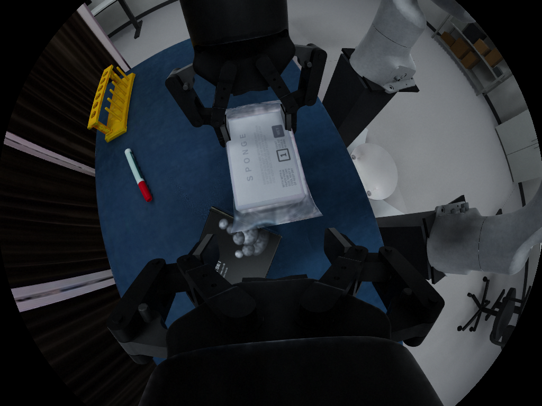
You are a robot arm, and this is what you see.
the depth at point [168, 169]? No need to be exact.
Somewhere near 35 centimeters.
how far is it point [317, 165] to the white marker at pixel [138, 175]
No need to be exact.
Looks like 37 centimeters.
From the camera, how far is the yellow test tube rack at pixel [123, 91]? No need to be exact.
Estimated at 35 centimeters.
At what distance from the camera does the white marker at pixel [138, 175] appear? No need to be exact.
The camera is 33 centimeters from the white marker at pixel [138, 175].
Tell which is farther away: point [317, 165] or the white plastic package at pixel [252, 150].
That's point [317, 165].
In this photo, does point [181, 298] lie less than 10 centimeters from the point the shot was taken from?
No.
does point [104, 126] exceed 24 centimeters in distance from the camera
Yes.
